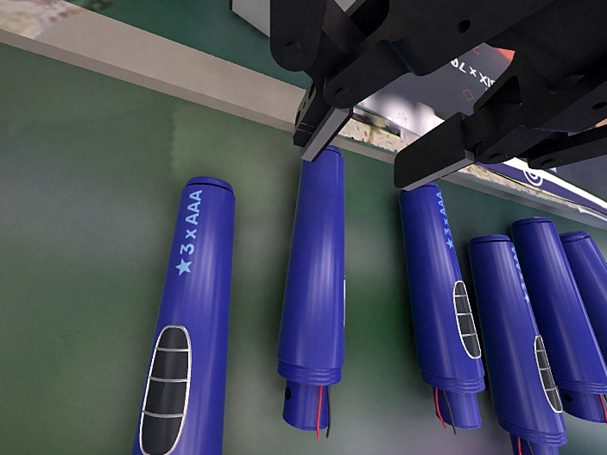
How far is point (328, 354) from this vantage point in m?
0.13

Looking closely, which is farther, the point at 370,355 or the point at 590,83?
the point at 370,355

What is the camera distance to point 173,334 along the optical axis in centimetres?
10.9

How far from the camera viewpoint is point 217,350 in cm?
11.6

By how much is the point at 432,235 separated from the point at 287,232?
0.11m

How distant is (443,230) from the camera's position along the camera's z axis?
186 mm

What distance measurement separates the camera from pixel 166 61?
6.30 inches

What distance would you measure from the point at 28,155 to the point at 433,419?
324 mm

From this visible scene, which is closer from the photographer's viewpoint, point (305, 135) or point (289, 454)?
point (305, 135)

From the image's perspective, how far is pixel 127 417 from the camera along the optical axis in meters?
0.12

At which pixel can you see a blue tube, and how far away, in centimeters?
(315, 368), 12.5 centimeters

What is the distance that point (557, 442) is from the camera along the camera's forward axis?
0.572 ft

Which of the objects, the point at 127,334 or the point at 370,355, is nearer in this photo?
the point at 127,334

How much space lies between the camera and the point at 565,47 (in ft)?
0.18

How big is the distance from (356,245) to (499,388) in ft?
0.51

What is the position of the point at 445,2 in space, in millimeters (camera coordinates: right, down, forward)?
(26, -41, 44)

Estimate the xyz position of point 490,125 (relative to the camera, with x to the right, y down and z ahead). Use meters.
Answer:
(0.069, -0.038, 0.091)

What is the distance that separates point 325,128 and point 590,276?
0.34 m
